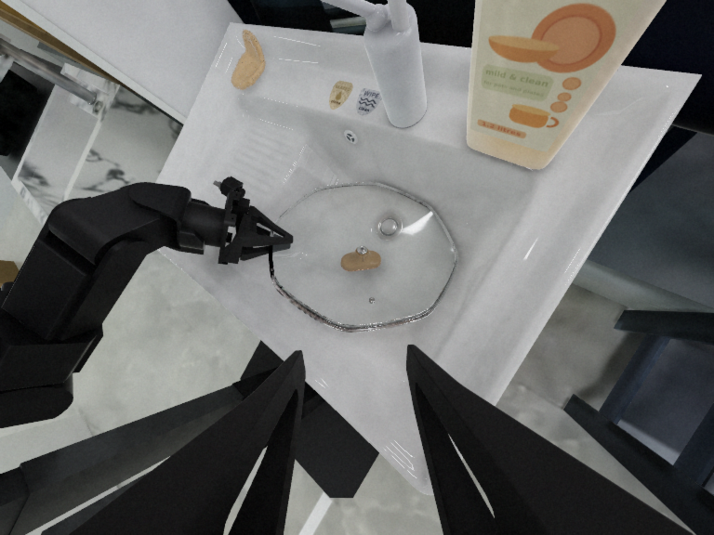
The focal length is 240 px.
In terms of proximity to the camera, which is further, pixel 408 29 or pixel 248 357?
pixel 248 357

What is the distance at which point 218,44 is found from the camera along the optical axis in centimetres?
50.8

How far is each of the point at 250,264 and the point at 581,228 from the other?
1.568 feet

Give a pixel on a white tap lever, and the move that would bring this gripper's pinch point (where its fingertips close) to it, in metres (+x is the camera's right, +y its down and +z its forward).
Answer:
(376,20), offset (0.020, -0.274, 0.120)

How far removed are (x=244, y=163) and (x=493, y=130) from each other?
47.0 centimetres

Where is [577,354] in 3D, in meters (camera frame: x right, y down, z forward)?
(0.756, 0.298, 0.814)

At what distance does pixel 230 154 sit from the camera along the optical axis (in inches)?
20.58

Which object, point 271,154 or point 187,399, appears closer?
point 271,154

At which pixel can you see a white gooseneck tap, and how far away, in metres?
[393,54], 0.237 metres

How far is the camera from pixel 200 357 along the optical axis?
1449 mm

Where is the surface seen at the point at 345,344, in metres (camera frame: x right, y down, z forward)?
(-0.016, 0.106, 0.329)

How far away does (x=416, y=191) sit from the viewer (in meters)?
0.444

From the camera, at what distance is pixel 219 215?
32.8 cm

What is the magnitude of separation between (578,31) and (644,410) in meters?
0.923

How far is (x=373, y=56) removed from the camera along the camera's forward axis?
0.245 meters

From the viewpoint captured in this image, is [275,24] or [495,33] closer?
[495,33]

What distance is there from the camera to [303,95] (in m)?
0.414

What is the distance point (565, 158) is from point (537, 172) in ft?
0.093

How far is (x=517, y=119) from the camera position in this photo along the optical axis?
214 mm
